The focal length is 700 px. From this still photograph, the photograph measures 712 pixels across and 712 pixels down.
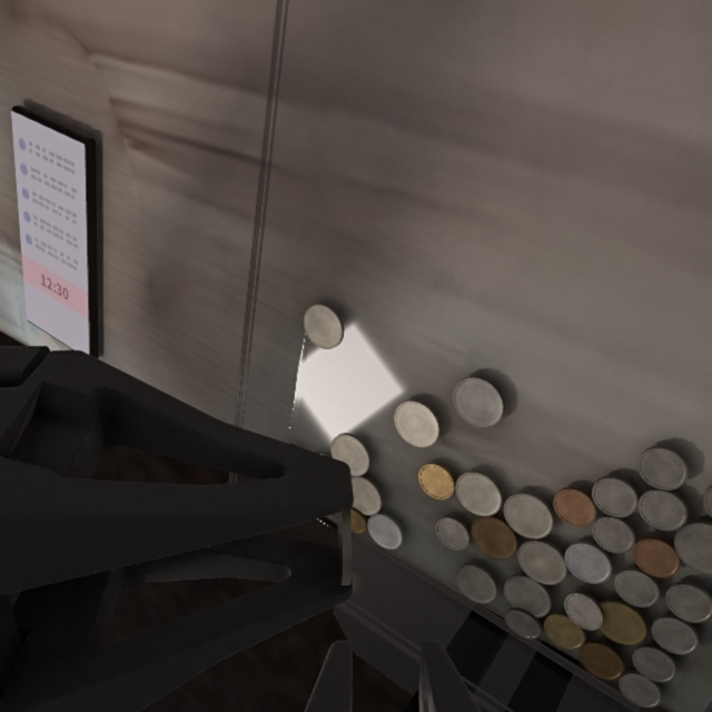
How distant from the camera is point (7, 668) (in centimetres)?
14.9

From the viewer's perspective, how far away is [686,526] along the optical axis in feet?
0.935

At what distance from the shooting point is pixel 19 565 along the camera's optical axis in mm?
126

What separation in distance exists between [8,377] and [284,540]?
0.253ft

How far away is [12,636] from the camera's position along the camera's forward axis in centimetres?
15.2

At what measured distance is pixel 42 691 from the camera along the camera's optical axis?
0.143 m

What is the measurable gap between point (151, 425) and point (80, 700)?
5.9 cm

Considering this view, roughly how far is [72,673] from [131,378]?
0.218 ft

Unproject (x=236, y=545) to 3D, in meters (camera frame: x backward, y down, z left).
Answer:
(-0.181, 0.049, 0.031)

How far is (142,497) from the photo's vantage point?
0.137 meters

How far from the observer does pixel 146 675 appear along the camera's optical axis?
0.489 ft

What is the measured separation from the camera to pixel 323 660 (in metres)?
1.751

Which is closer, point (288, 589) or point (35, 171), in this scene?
point (288, 589)

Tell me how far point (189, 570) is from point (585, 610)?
21.5 centimetres

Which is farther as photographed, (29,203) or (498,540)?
(29,203)

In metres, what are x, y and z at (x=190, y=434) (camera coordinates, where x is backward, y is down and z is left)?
(-0.165, 0.018, 0.039)

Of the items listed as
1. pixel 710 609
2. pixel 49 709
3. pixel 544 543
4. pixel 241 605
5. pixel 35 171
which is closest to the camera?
pixel 49 709
